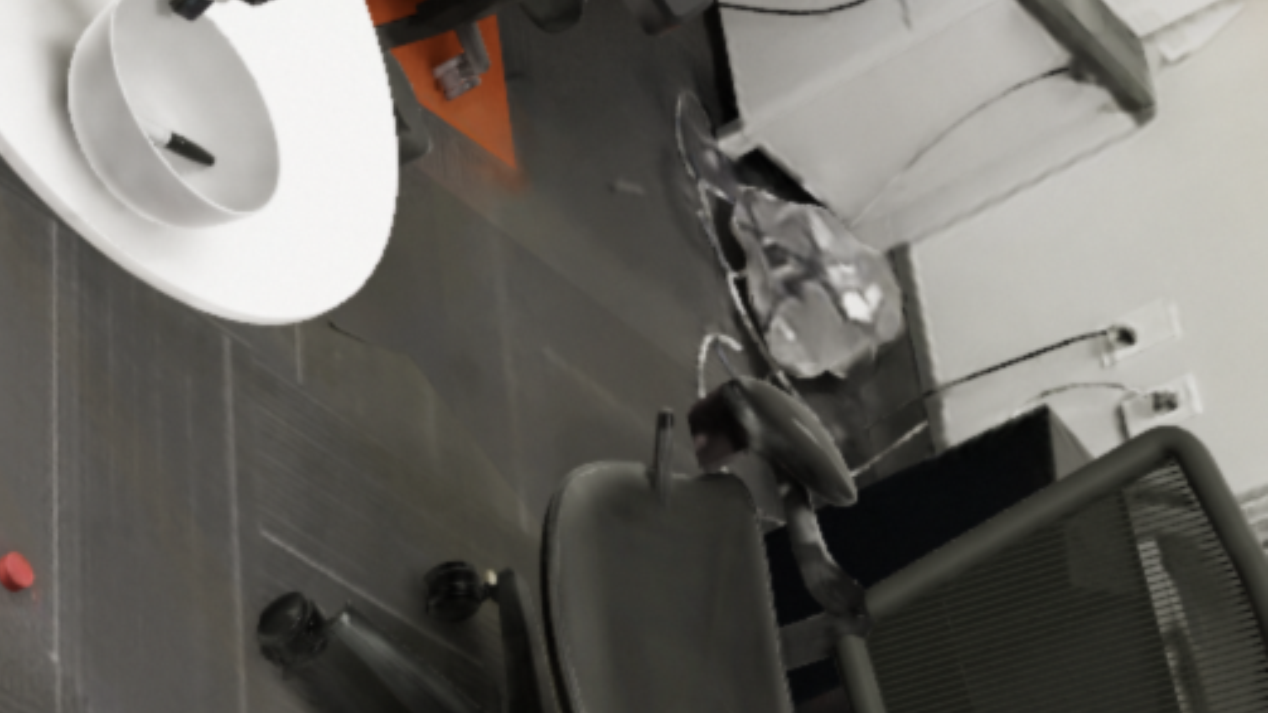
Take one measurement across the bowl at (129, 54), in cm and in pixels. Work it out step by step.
Physical size ≈ 16.1 cm
Opposite edges: (111, 0), (223, 223)
Apparent size = sqrt((223 - 111)^2 + (223 - 0)^2) = 250 px
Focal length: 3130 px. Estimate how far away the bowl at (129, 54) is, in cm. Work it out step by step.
Depth = focal length * physical size / apparent size = 3130 * 16.1 / 250 = 201.6 cm
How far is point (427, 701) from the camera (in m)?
3.315
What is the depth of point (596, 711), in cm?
302.7
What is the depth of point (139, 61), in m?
2.125
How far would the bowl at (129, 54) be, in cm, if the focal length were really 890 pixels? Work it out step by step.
Depth = focal length * physical size / apparent size = 890 * 16.1 / 250 = 57.3 cm
